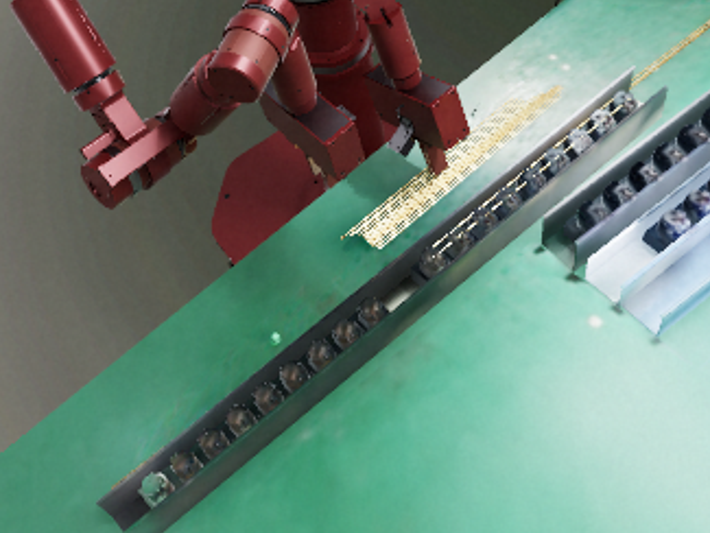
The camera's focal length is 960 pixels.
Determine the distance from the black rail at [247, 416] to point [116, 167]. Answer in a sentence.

From the black rail at [247, 416] to point [116, 167] it is 33.5 cm.

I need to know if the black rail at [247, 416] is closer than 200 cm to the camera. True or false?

true

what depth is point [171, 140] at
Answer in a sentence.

Looking through the camera, point [171, 140] is about 115.4 cm away.

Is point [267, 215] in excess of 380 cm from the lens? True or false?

false

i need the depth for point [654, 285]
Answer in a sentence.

Point [654, 285] appears at a camera distance of 122.8 cm.

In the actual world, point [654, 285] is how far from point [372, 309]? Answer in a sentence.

The straight-line distance between point [654, 285] and point [372, 309] is 35.0 cm.

